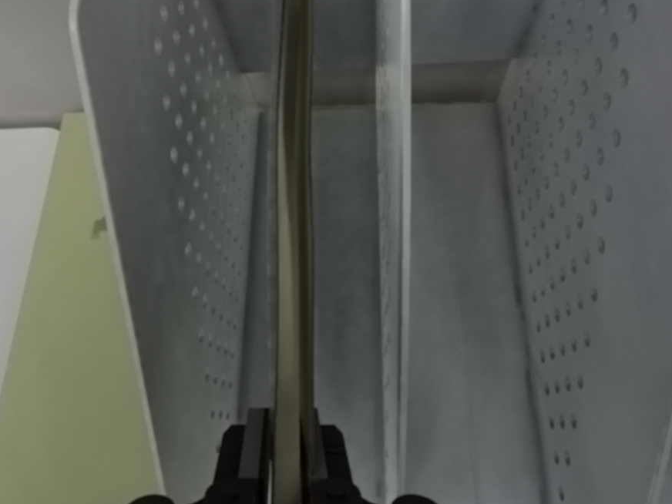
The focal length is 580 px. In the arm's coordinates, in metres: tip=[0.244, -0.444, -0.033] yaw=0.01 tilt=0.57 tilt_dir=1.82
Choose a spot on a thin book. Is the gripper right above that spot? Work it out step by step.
Thin book: at (292, 159)
Going straight down, the gripper lands at: (293, 446)
Error right in the image ≈ 0.008 m
Error up in the image ≈ 0.081 m
Image right, in the arm's axes = (cos(yaw), sin(yaw)) = (cos(0.01), sin(0.01)) = (1.000, 0.010)
Image up, in the arm's axes = (-sin(yaw), cos(yaw)) = (-0.010, 1.000)
Move = error right * image right + error up * image up = 0.008 * (1.000, 0.010) + 0.081 * (-0.010, 1.000) = (0.007, 0.081) m
Target = tip + move = (0.244, -0.444) + (0.007, 0.081) = (0.251, -0.363) m
Length of the move = sqrt(0.007^2 + 0.081^2) = 0.081 m
Lined up (within 0.02 m)? 0.081 >= 0.02, so no
